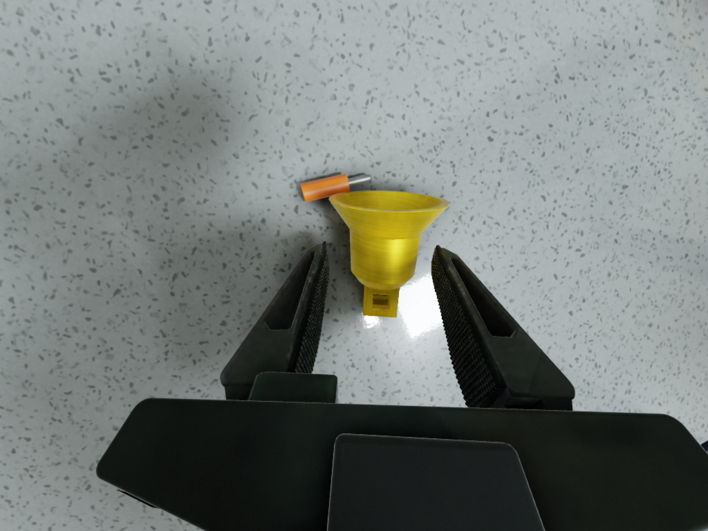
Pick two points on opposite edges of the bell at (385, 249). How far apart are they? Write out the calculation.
Actual span ≈ 6.8 cm
Edges: (382, 316), (389, 190)
Apparent span = √((389 − 382)² + (316 − 190)²) = 126 px
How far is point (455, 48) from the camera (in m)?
0.134
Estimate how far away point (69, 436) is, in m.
0.139
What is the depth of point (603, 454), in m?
0.043
